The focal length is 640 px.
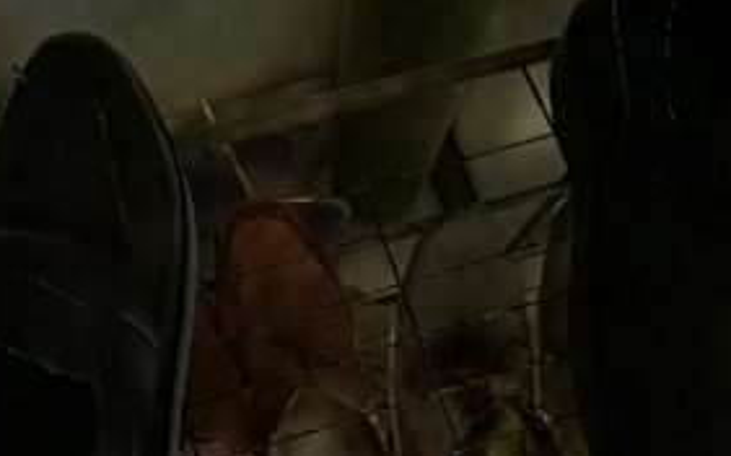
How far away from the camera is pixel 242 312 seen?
1.507 feet

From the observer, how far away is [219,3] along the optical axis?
612 mm

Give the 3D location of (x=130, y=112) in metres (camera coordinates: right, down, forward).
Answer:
(-0.112, -0.053, 0.297)

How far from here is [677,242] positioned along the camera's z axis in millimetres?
274

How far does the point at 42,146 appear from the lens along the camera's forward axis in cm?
27.5

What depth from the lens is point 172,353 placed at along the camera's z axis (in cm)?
26.7

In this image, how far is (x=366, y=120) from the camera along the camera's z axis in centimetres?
73.5

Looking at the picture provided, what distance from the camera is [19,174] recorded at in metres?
0.27

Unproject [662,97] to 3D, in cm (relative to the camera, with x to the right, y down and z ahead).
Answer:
(11.3, -4.8, 29.0)

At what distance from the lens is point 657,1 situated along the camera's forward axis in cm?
30.4

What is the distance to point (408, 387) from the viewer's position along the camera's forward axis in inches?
17.92
